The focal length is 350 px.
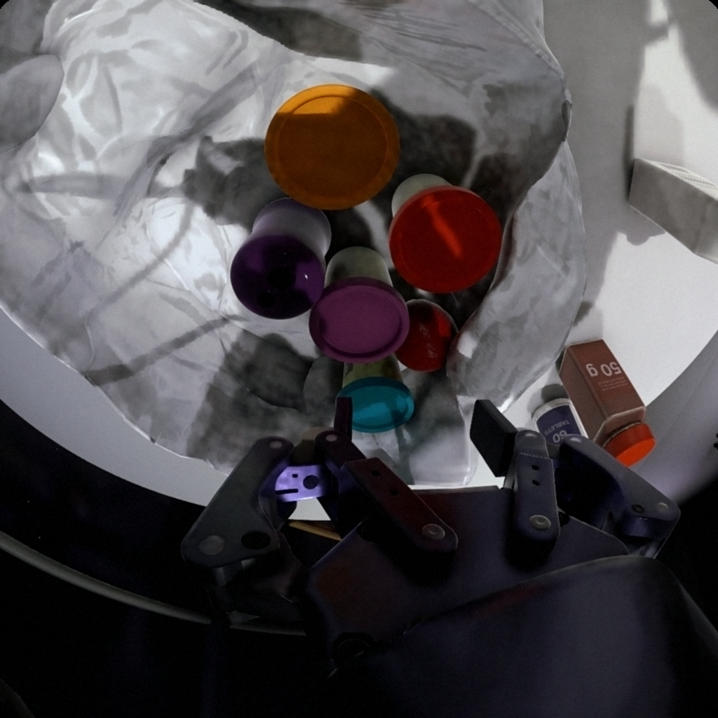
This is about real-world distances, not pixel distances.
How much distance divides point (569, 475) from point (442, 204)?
0.120 meters

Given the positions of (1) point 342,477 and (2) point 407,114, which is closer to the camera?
(1) point 342,477

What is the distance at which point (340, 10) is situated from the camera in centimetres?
7.6

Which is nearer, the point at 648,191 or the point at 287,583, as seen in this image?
the point at 287,583

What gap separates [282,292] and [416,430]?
0.129 metres

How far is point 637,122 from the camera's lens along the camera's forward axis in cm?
12.9

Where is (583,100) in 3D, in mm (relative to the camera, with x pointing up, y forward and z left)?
(148, 128, -128)

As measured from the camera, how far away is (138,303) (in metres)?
0.182

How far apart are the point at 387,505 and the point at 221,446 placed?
0.442ft

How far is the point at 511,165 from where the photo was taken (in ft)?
0.411

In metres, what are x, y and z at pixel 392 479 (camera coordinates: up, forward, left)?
(-0.032, 0.088, -0.009)

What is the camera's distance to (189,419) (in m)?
0.172

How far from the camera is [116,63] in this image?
76mm

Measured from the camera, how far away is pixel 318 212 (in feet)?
0.580

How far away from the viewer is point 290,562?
0.069 meters

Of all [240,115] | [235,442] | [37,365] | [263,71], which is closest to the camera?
[263,71]

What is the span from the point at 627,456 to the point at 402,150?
0.835 feet
